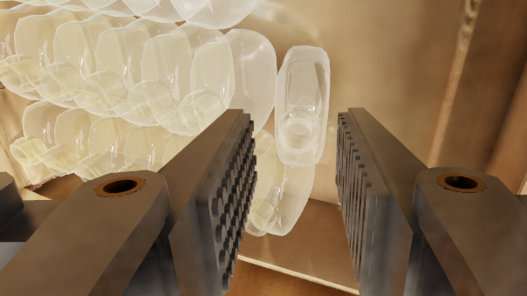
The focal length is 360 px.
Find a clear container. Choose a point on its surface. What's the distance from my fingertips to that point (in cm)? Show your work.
Where the fingertips would meet: at (296, 150), depth ≈ 10.6 cm
Clear container: at (297, 101), depth ≈ 10.9 cm
Forward = object depth − fingertip depth = 10.9 − 10.6 = 0.3 cm
Right of the fingertips ≈ 0.0 cm
Down from the fingertips ≈ -1.5 cm
Total distance = √(forward² + right² + down²) = √(0.3² + 0.0² + (-1.5)²) = 1.5 cm
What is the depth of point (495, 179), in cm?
4.7
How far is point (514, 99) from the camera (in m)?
0.119
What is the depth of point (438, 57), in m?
0.122
